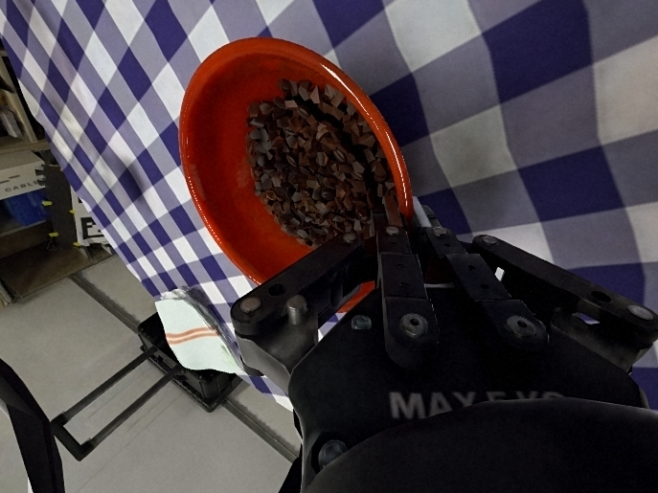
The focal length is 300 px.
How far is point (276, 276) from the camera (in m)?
0.097
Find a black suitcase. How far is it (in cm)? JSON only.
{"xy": [154, 350], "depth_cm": 117.0}
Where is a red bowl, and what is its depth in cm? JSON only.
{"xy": [260, 66], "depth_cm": 15.8}
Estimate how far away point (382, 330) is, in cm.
8.1
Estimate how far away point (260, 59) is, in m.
0.146
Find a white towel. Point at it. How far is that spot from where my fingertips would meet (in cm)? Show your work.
Where the fingertips would meet: pixel (398, 210), depth ≈ 16.9 cm
White towel: pixel (194, 326), depth ≈ 52.7 cm
Ahead = object depth - fingertip depth = 52.7 - 16.9 = 35.8 cm
Right of the fingertips ≈ -29.3 cm
Down from the fingertips ≈ 17.4 cm
Straight-line distance = √(ahead² + right² + down²) = √(35.8² + (-29.3)² + 17.4²) = 49.4 cm
